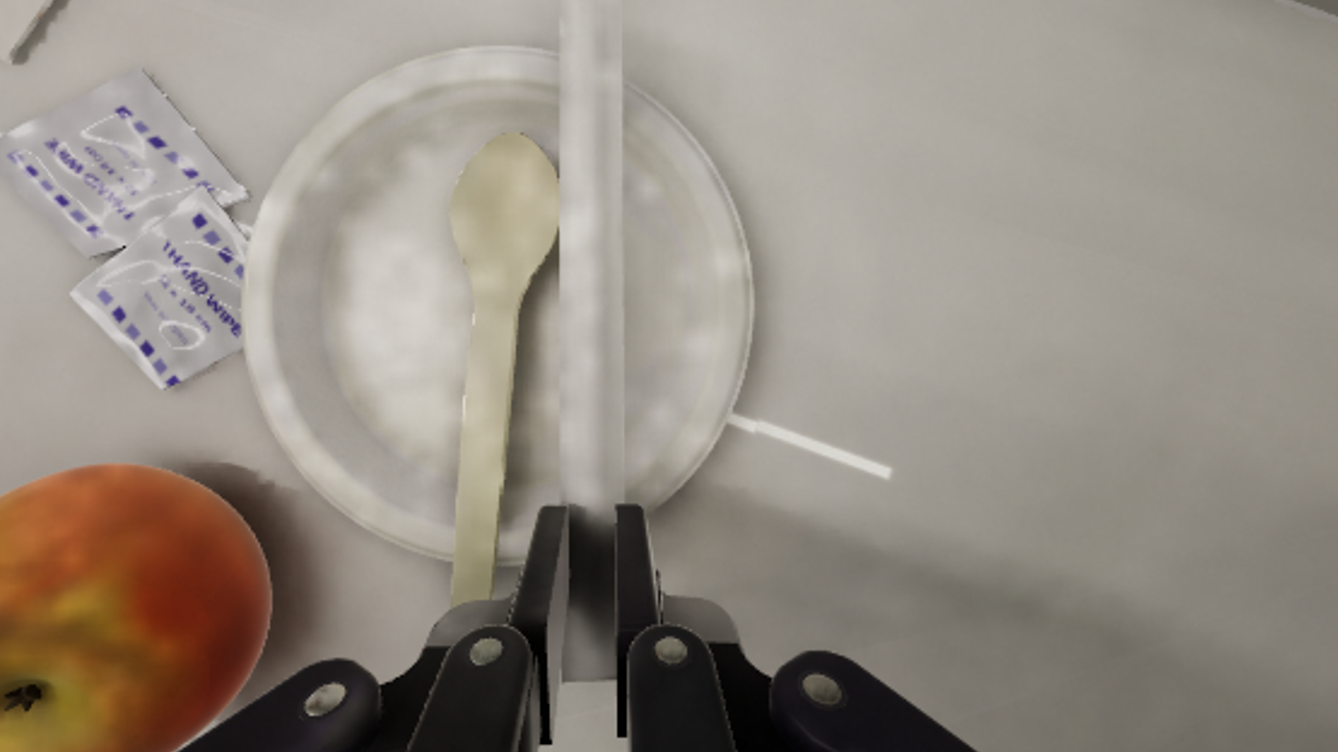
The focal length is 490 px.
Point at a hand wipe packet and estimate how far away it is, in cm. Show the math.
Pixel: (131, 169)
Opposite edges: (75, 98), (140, 233)
Size in the image = √((140 − 75)² + (233 − 98)²) = 150 px
Real size ≈ 5.0 cm
Depth = focal length × real size / size in the image = 490 × 5.0 / 150 = 16.3 cm
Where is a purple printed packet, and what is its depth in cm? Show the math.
Pixel: (189, 300)
Opposite edges: (136, 238), (230, 356)
Size in the image = √((230 − 136)² + (356 − 238)²) = 151 px
Real size ≈ 4.8 cm
Depth = focal length × real size / size in the image = 490 × 4.8 / 151 = 15.6 cm
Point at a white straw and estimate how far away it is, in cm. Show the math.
Pixel: (589, 321)
Opposite edges: (559, 313), (624, 313)
Size in the image = 624 − 559 = 65 px
Real size ≈ 1.5 cm
Depth = focal length × real size / size in the image = 490 × 1.5 / 65 = 11.3 cm
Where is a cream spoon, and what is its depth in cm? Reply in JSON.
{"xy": [483, 203], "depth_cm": 15.5}
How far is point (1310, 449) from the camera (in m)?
0.16
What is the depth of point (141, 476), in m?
0.13
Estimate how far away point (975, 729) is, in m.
0.16
